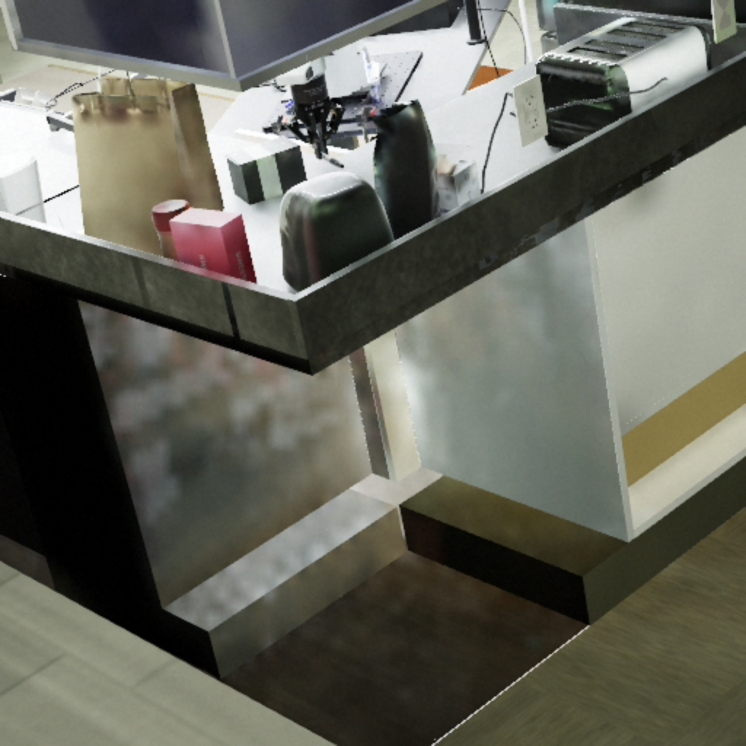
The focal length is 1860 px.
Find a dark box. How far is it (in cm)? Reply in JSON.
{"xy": [260, 169], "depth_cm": 366.4}
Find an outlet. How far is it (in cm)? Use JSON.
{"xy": [528, 120], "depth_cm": 325.6}
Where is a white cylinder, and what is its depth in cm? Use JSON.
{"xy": [8, 163], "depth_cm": 360.3}
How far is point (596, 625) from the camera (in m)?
3.71
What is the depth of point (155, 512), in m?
3.75
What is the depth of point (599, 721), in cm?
343.6
